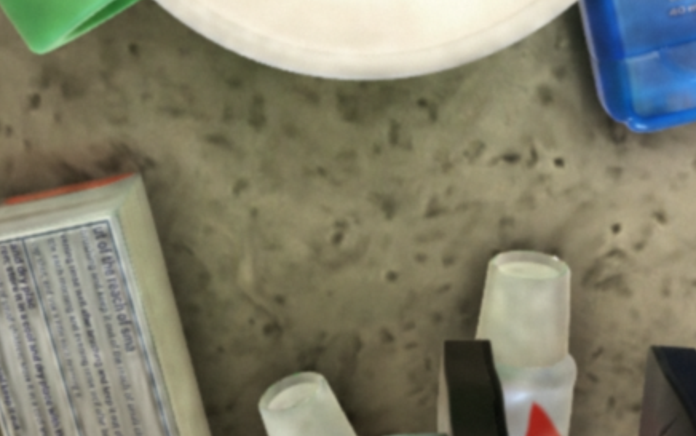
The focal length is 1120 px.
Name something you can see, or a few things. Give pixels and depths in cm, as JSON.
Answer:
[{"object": "long toothpaste box", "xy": [104, 310], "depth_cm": 20.8}]

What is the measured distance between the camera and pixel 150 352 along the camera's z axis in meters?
0.209

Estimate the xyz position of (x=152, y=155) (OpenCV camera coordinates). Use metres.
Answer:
(-0.040, -0.013, 0.230)

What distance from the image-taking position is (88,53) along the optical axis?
0.225m

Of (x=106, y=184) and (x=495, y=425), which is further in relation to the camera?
(x=106, y=184)

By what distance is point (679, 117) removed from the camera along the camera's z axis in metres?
0.206

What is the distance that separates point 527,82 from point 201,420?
0.321 ft

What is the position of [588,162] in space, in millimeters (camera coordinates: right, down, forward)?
(48, -11, 226)

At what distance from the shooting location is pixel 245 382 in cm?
24.4

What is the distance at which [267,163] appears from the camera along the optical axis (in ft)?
0.753

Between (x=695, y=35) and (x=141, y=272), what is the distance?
0.363 feet

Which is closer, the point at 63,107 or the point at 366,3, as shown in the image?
the point at 366,3

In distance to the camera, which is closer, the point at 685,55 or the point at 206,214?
the point at 685,55

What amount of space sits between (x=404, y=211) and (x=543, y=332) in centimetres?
3.9

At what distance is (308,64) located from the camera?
136 mm

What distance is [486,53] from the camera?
0.441 feet

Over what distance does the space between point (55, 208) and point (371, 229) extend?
63 mm

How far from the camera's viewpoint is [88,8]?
15.1cm
